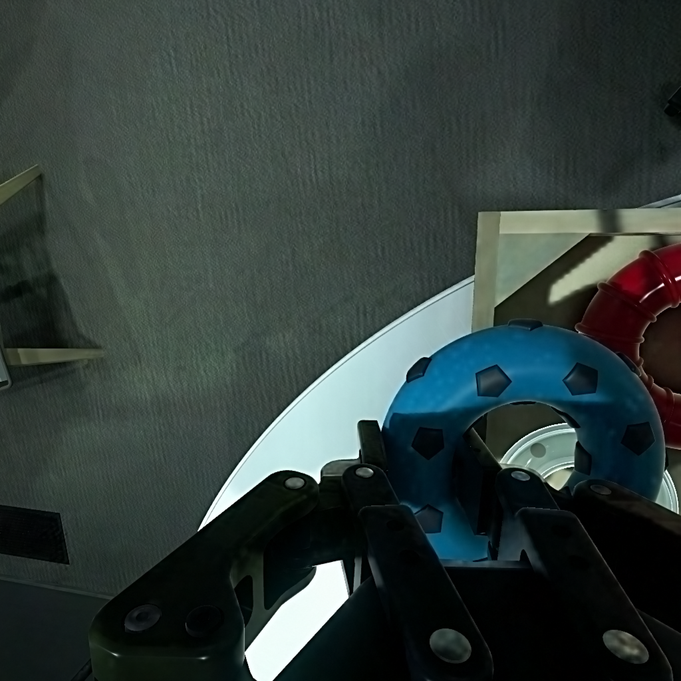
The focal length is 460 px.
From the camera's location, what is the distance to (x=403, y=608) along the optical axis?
72 mm

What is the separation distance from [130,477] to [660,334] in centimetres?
187.3

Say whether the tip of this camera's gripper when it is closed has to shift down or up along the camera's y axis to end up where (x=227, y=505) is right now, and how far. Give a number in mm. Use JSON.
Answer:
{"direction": "down", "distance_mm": 75}

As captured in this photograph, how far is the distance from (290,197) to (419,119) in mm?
413

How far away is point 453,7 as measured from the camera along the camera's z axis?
113.8cm

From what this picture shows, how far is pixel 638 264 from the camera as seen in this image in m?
0.197

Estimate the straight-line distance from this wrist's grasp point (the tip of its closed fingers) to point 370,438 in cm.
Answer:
2.7

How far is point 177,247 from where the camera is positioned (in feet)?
4.903

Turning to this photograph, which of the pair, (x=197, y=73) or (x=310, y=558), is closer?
(x=310, y=558)

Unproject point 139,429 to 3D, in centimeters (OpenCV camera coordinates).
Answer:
(-73.6, 32.5, 168.7)

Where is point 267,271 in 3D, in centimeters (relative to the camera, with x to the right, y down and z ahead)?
(-22.6, -21.4, 141.9)

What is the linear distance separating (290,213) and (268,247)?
126 mm

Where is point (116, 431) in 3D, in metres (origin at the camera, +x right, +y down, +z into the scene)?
(-0.838, 0.339, 1.721)

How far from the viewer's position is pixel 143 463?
1.712 m

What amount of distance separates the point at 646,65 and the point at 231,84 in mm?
1060

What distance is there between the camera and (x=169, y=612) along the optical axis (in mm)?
75

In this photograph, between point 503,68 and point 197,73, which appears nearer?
point 503,68

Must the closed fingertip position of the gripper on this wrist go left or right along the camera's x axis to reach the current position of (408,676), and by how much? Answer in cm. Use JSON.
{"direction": "left", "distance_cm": 1.7}

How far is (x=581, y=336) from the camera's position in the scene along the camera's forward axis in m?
0.147

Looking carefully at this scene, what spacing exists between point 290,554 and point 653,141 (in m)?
1.318

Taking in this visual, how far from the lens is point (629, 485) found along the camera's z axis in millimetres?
148

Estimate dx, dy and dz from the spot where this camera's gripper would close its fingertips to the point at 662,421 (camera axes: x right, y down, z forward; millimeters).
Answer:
(113, -4, 30)

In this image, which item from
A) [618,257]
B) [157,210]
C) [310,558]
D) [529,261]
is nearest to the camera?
[310,558]

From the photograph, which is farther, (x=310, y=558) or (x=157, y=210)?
(x=157, y=210)

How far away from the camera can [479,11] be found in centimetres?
112.3

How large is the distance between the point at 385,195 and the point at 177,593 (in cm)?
128.2

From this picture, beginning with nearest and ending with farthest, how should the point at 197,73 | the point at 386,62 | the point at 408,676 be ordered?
the point at 408,676 < the point at 386,62 < the point at 197,73
